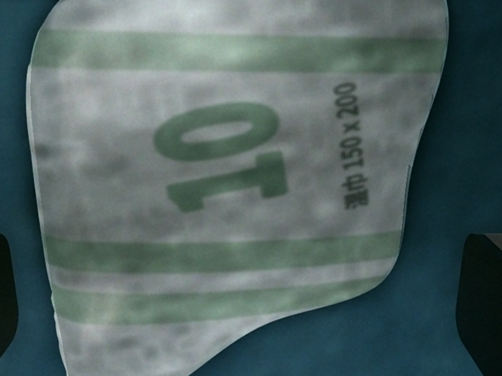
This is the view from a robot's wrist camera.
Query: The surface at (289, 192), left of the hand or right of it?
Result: Right, judging by the image.
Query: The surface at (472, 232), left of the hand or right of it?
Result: Right, judging by the image.
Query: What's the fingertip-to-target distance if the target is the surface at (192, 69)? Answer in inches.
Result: approx 1.6 inches
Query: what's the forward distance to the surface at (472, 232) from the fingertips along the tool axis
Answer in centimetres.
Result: 2.3 centimetres ahead.
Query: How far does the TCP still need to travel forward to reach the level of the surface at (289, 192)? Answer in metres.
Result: 0.010 metres forward.
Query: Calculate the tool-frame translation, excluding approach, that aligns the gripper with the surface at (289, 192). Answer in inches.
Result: Shift 0.4 inches right and 0.5 inches up.
